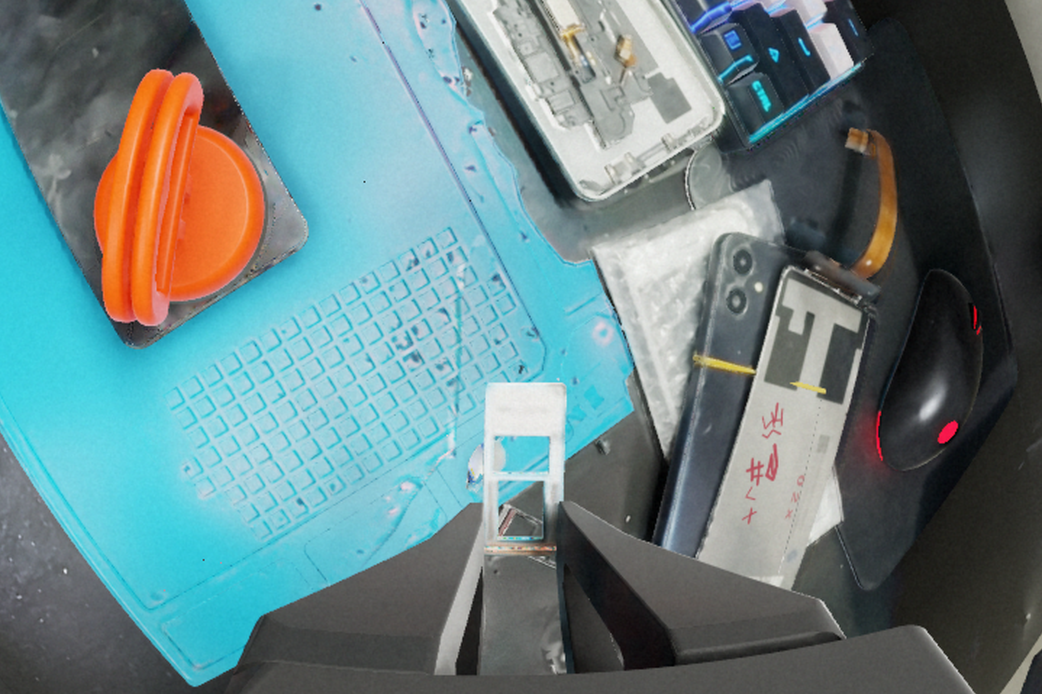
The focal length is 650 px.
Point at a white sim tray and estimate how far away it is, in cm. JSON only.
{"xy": [538, 399], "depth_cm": 12.6}
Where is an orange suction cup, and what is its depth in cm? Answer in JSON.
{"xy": [171, 248], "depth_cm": 16.0}
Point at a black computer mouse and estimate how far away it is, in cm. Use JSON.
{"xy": [939, 403], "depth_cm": 28.8}
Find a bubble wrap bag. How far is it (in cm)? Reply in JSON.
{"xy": [642, 290], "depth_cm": 25.6}
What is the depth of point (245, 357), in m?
0.215
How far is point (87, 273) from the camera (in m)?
0.185
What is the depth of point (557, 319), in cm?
25.0
